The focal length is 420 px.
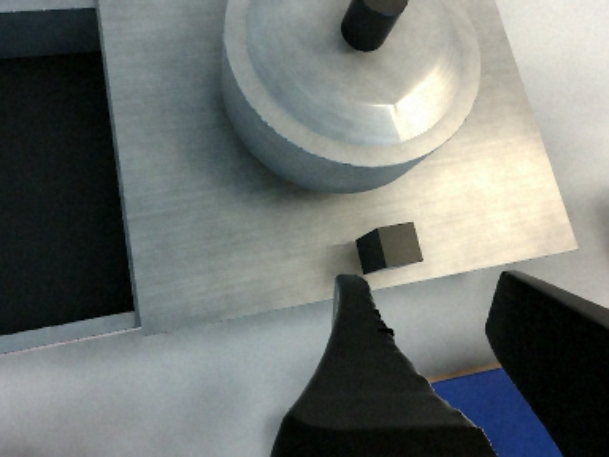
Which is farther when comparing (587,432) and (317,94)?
(317,94)

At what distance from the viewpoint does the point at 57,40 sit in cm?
17.8

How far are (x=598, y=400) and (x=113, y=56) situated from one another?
0.18 m

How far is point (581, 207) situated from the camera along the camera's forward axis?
0.831ft

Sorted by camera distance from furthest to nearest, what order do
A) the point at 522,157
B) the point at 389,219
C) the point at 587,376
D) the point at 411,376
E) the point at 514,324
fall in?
the point at 522,157, the point at 389,219, the point at 514,324, the point at 587,376, the point at 411,376

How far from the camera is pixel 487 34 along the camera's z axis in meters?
0.20

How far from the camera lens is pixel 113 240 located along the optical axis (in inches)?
6.87

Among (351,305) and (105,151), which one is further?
(105,151)

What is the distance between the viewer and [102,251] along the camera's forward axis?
17.2cm

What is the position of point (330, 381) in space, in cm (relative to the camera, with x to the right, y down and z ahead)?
(0.4, 2.2, 6.1)

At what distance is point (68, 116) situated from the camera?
7.15 inches

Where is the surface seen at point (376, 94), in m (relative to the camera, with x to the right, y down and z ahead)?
(0.023, -0.044, 0.139)

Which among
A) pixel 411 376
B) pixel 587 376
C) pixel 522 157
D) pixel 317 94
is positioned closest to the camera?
pixel 411 376

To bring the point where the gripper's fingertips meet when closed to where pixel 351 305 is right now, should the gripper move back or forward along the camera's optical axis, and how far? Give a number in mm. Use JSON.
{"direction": "back", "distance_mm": 28}

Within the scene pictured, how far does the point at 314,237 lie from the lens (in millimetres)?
161

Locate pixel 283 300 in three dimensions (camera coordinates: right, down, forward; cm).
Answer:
(-0.8, 2.6, 15.3)

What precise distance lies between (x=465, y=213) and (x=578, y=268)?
11.2 cm

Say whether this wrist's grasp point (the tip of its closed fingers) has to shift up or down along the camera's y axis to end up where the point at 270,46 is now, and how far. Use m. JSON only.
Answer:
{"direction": "up", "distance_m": 0.079}

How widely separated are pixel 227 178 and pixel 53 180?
8.1 cm

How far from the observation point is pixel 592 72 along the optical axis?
278 millimetres

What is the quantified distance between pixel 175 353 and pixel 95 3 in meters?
0.15

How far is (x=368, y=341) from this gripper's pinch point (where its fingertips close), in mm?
49

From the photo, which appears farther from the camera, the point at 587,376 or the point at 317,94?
the point at 317,94

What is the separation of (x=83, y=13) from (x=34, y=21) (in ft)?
0.07

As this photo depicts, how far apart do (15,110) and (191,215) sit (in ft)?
0.33

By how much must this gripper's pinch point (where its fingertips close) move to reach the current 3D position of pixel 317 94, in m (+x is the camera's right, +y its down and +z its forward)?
(-0.029, -0.063, 0.015)

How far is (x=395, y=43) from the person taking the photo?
146 mm
